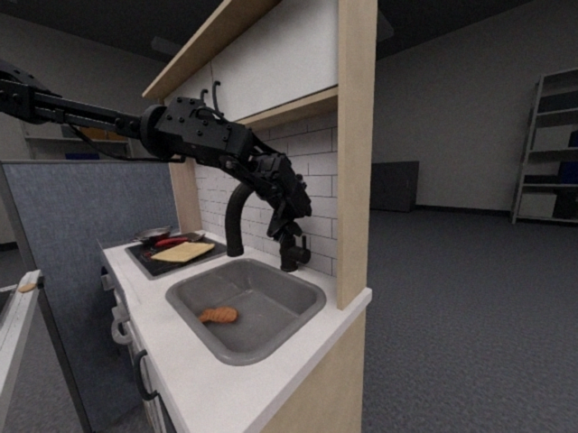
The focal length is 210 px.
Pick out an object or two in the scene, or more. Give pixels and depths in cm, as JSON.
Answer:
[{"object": "yellow rectangular sheet", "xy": [186, 253], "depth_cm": 50.2}, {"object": "silver metal wok", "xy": [147, 237], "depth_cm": 58.2}, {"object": "orange toy", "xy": [222, 317], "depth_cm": 35.9}]

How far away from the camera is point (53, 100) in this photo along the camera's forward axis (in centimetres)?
19.4

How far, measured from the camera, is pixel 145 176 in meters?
0.710

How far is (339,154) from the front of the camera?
0.248m

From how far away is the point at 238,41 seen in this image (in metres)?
0.348

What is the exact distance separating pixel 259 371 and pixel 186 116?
0.844 feet

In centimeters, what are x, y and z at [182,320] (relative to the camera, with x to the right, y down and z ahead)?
(-14.7, 14.5, 28.6)

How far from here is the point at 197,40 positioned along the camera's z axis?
355mm

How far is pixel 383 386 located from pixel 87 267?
111.9cm

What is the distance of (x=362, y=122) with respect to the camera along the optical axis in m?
0.268

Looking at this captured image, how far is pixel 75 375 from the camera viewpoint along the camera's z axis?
63.7 cm

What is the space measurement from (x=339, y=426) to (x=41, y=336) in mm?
1693

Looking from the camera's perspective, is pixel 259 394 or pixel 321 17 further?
pixel 321 17

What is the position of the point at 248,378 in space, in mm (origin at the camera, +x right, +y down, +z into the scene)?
(-39, 158, 201)

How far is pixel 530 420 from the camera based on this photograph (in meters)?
0.675

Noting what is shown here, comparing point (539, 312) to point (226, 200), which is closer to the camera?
point (226, 200)

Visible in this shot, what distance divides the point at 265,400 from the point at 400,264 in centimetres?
189.2
